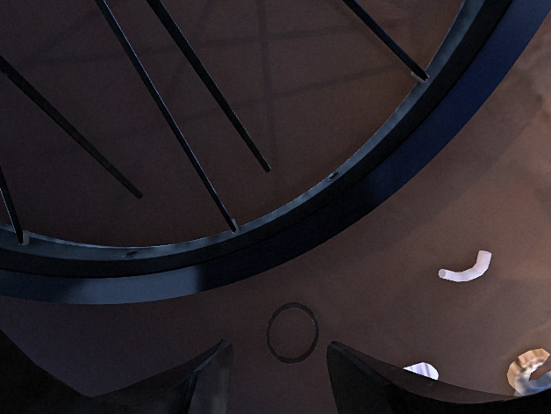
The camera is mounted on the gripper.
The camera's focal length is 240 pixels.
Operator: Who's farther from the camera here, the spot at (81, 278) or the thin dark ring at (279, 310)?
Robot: the thin dark ring at (279, 310)
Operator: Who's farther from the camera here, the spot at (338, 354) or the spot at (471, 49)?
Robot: the spot at (338, 354)
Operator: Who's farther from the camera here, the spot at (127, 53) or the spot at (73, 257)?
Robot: the spot at (73, 257)
